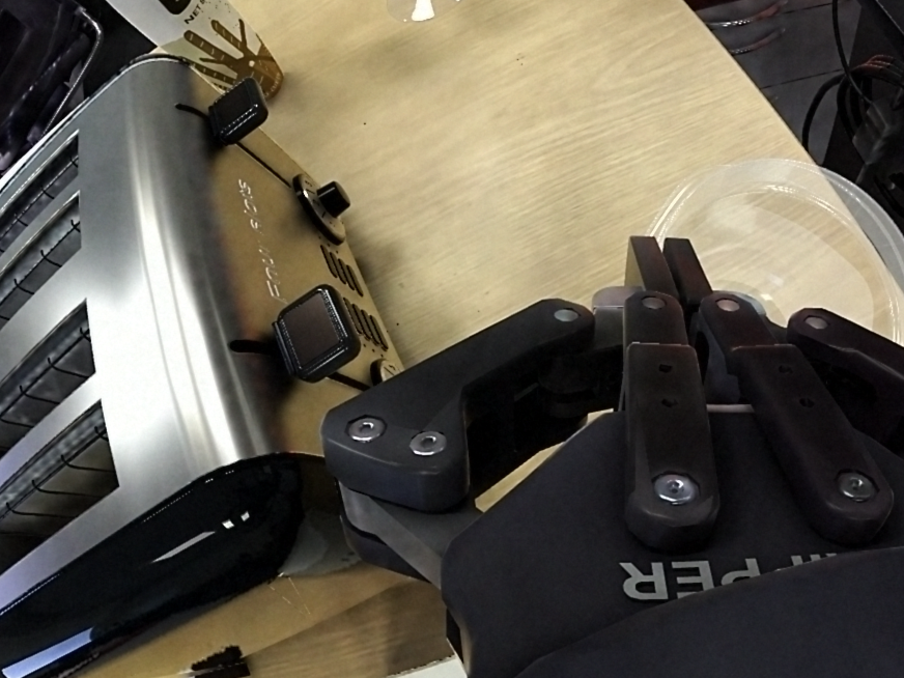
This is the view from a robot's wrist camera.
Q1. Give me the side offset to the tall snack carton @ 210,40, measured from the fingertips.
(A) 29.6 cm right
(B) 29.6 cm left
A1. B

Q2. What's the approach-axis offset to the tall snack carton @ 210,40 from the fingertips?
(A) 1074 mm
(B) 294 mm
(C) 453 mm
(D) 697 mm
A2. B

